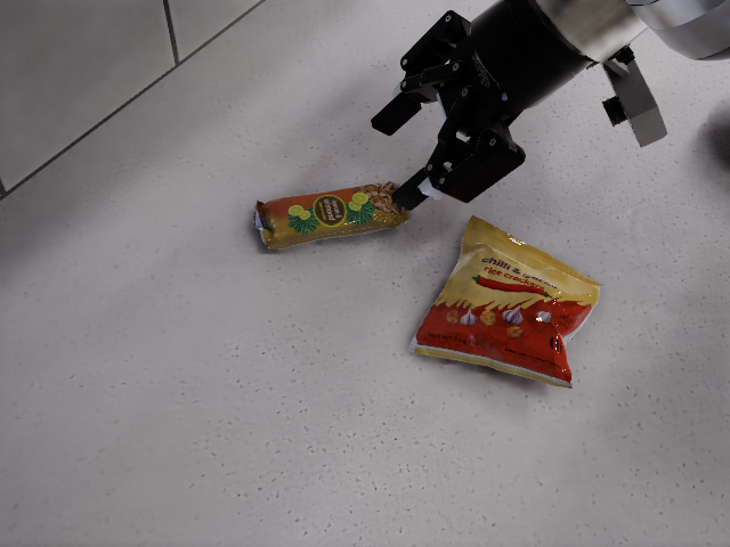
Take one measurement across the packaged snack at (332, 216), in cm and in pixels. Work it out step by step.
Physical size ~ 3.8 cm
Edge pixels: (329, 191), (335, 237)
Apparent size = sqrt((335 - 329)**2 + (237 - 191)**2) = 46 px
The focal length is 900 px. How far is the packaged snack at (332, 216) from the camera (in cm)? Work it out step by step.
Distance from the camera = focal length * physical size / apparent size = 900 * 3.8 / 46 = 74.3 cm
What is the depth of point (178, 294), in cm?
70.5
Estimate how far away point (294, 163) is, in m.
0.78
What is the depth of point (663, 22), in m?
0.47
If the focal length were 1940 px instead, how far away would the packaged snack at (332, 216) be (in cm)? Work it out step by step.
Distance from the camera = focal length * physical size / apparent size = 1940 * 3.8 / 46 = 160.3 cm
